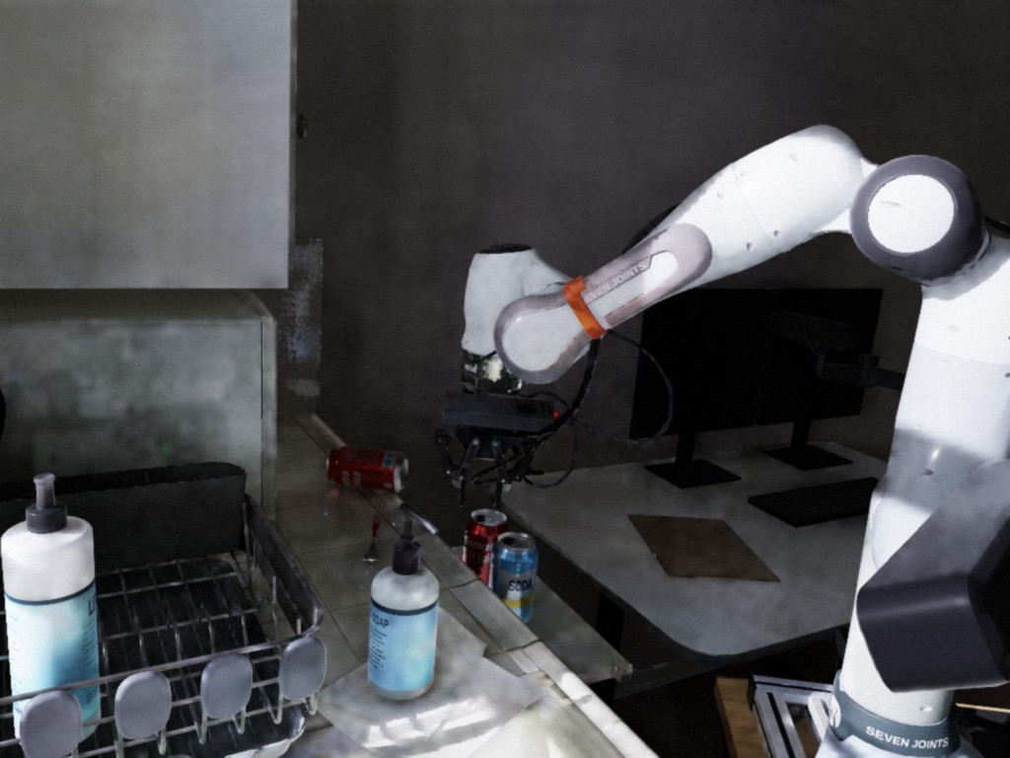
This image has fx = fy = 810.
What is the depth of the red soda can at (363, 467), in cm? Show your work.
True size: about 13.1 cm
Edge pixels: (327, 463), (407, 473)
Size in pixels = sqrt((407 - 327)^2 + (473 - 463)^2) = 81 px
Depth = focal length * true size / size in pixels = 810 * 13.1 / 81 = 131.0 cm
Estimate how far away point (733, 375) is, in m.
2.08
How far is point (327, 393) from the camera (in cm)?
171.0
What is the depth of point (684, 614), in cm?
140.4
